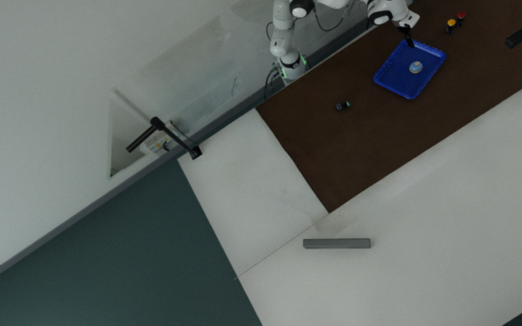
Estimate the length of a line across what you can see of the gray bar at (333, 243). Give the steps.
Actual span ≈ 31.8 cm
Edges: (303, 244), (370, 243)
Span in pixels = sqrt((370 - 303)^2 + (244 - 243)^2) = 67 px
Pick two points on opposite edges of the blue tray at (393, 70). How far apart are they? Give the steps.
Actual span ≈ 26.7 cm
Edges: (391, 53), (428, 81)
Span in pixels = sqrt((428 - 391)^2 + (81 - 53)^2) = 46 px
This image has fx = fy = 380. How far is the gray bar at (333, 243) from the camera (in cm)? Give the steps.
Depth = focal length * actual span / span in pixels = 380 * 31.8 / 67 = 180.4 cm
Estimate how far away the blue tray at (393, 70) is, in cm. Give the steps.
Depth = focal length * actual span / span in pixels = 380 * 26.7 / 46 = 220.6 cm
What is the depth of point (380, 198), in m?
1.918
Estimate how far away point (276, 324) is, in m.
1.839
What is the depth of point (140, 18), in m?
2.157
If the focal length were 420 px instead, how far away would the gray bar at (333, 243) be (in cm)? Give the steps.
Depth = focal length * actual span / span in pixels = 420 * 31.8 / 67 = 199.3 cm
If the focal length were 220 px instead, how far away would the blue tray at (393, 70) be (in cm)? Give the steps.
Depth = focal length * actual span / span in pixels = 220 * 26.7 / 46 = 127.7 cm
